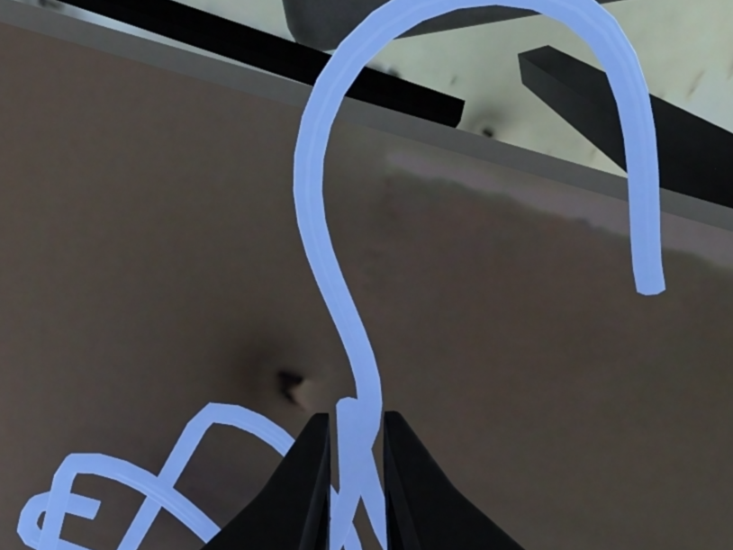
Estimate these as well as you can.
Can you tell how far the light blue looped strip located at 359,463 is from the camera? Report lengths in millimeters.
Somewhere near 112 mm.
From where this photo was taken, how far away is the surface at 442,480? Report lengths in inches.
Its depth is about 3.2 in.
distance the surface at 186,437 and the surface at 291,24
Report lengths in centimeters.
Roughly 58.5 cm.
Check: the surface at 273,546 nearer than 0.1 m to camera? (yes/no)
yes
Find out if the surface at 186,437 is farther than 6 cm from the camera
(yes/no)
yes
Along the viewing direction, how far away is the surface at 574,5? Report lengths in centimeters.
7.6 cm from the camera.
